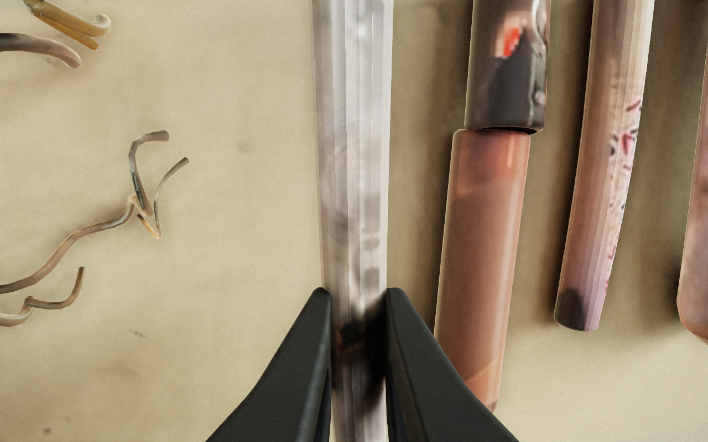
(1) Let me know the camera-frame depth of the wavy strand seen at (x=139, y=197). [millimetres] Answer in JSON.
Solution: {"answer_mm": 98}
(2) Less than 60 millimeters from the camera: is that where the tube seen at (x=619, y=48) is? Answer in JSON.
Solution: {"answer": false}
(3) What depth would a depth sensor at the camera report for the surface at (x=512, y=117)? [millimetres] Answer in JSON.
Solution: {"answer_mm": 106}
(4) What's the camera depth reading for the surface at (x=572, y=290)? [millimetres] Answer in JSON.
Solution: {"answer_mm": 129}
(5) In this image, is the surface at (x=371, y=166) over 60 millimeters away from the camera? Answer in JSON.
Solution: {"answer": true}
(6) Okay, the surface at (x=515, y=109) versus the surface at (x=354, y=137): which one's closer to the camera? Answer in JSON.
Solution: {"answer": "surface at (x=354, y=137)"}
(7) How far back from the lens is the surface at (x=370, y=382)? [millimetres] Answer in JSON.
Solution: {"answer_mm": 90}
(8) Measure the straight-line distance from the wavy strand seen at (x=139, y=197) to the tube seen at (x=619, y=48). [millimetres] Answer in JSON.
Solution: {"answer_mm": 122}
